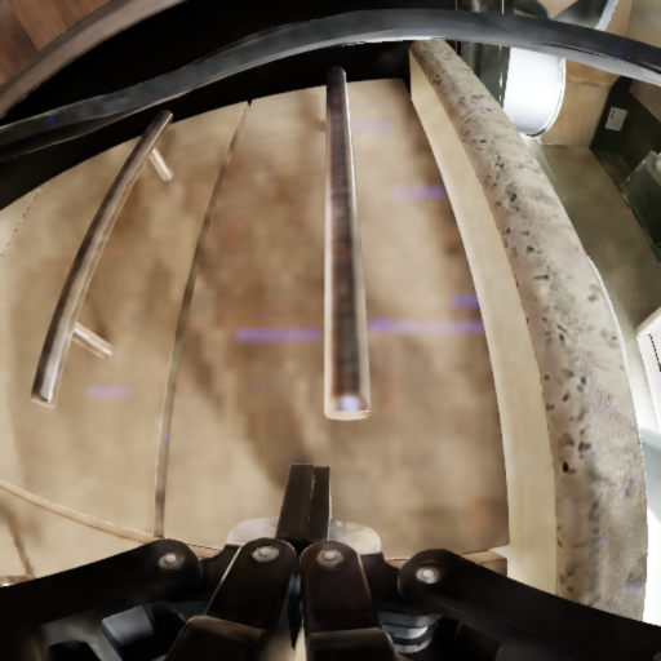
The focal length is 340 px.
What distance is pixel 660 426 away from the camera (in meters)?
0.519

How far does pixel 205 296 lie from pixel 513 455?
0.144 m

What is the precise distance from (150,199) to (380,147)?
15.3cm

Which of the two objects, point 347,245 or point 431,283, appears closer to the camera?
point 347,245

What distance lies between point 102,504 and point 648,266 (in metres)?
1.217

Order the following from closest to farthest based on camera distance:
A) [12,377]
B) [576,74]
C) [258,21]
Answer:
[12,377] → [258,21] → [576,74]

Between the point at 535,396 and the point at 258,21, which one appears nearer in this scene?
the point at 535,396

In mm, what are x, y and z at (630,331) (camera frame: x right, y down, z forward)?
(758, 2, 635)

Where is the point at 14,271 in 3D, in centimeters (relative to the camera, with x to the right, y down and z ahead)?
(-27.9, -5.2, 20.9)

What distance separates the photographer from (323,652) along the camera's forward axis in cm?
3.0

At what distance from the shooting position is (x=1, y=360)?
166 millimetres

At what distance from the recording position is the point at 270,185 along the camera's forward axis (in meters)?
0.179

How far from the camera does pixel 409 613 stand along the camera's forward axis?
0.045 meters

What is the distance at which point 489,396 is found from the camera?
112 mm

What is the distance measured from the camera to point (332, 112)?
0.464 feet

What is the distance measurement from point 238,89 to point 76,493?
11.99 inches

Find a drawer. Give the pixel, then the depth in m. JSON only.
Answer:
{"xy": [13, 216], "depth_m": 0.270}

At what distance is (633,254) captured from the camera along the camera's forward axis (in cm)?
71.7
